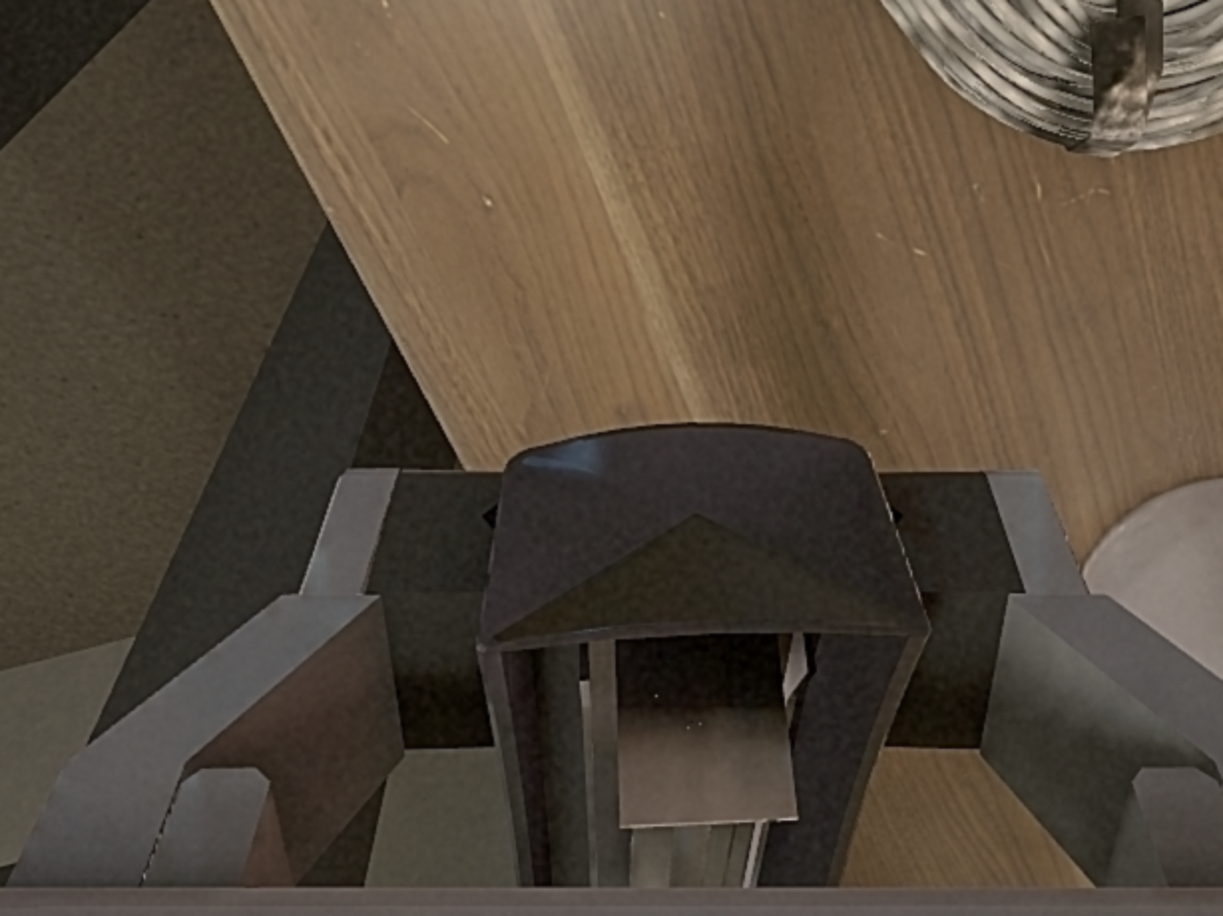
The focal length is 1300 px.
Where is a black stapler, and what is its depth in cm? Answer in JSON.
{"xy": [654, 602], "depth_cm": 8.9}
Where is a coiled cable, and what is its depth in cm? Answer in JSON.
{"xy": [1118, 58], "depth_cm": 43.5}
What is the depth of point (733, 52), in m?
0.493
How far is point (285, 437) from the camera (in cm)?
108.3
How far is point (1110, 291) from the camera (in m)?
0.549
